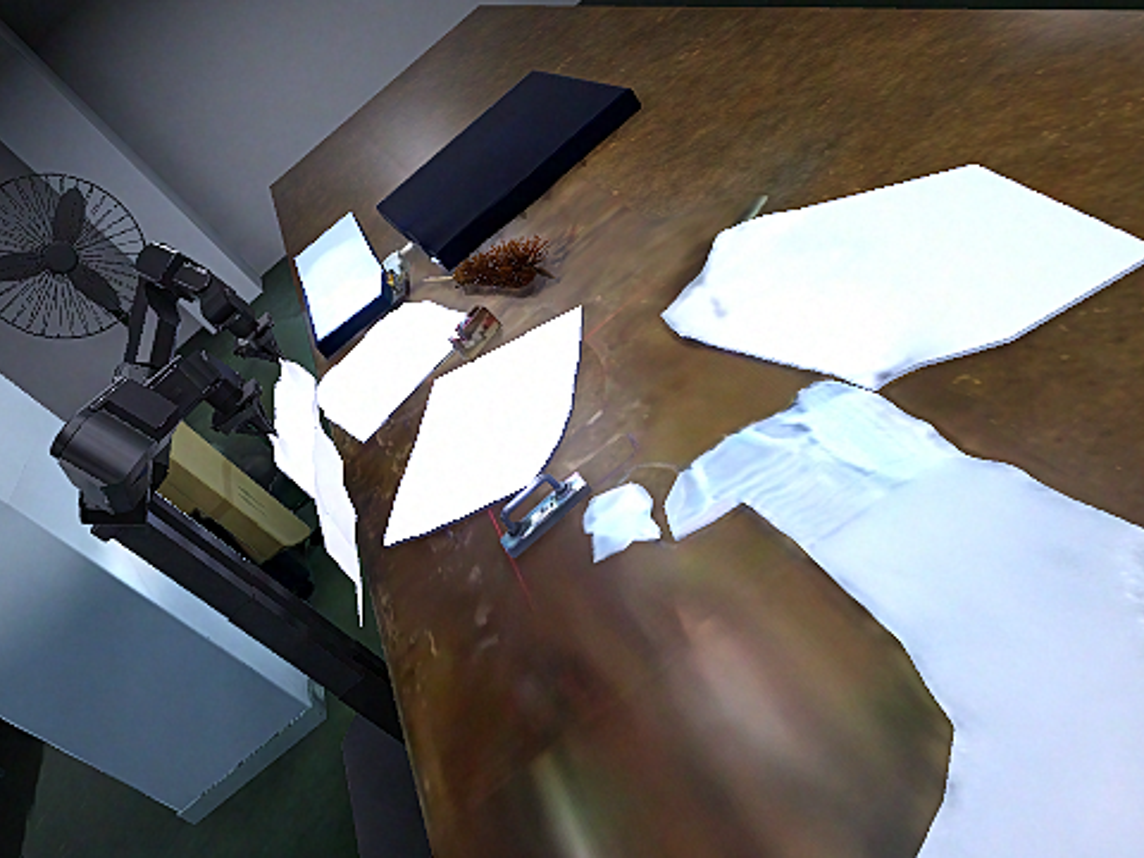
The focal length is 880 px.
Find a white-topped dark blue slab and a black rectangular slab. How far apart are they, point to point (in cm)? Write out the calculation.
White-topped dark blue slab: pixel (337, 289), depth ≈ 315.8 cm
Black rectangular slab: pixel (480, 191), depth ≈ 289.6 cm
Gap in the image plane ≈ 60.6 cm
Depth gap = 315.8 - 289.6 = 26.2 cm
Straight-line distance = sqrt(gap in the image plane^2 + depth gap^2) = sqrt(60.6^2 + 26.2^2) = 66.0 cm
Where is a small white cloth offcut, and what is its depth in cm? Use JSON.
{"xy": [625, 515], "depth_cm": 149.5}
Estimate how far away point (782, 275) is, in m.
1.699
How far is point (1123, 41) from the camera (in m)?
1.585
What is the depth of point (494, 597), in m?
1.570
